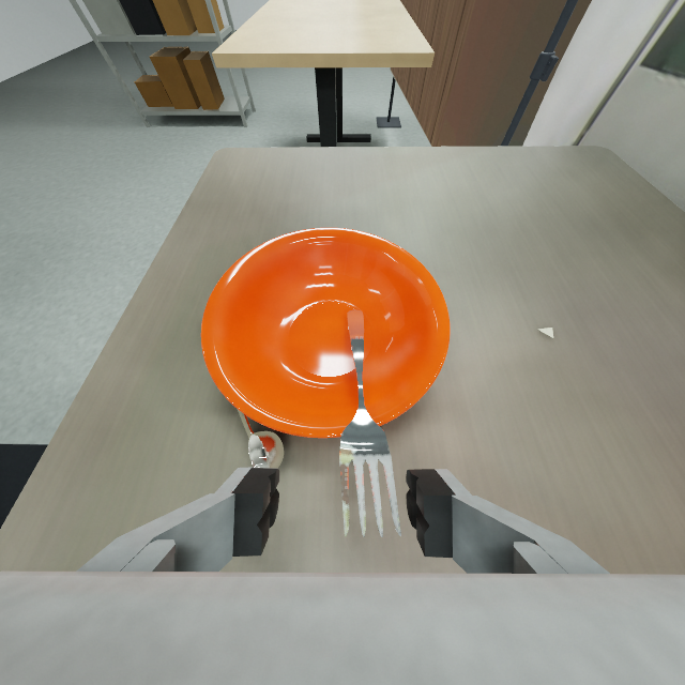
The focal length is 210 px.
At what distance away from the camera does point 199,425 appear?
169 mm

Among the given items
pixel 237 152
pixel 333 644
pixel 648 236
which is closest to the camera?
pixel 333 644

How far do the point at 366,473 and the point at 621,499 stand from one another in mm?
176

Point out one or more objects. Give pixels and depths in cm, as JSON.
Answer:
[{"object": "silver utensil", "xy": [363, 447], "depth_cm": 10.5}, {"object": "orange-red bowl", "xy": [301, 306], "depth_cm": 20.5}, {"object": "silver spoon", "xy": [271, 447], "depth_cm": 13.9}]

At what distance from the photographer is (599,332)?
206 millimetres

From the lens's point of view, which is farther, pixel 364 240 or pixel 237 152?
pixel 237 152

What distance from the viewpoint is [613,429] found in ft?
0.55

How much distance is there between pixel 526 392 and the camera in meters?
0.18

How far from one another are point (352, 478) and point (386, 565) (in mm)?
50

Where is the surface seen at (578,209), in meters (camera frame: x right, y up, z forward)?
(0.330, 0.186, 0.295)

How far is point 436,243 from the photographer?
265 millimetres

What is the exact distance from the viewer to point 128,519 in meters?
0.14

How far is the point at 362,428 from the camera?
11.3cm

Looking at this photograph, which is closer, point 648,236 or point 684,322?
point 684,322

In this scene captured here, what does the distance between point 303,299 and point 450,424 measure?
0.17m

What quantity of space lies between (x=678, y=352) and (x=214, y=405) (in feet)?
1.38

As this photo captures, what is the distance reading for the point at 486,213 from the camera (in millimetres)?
292

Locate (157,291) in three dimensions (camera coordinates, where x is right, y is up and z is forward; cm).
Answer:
(-20.3, 5.6, 23.2)
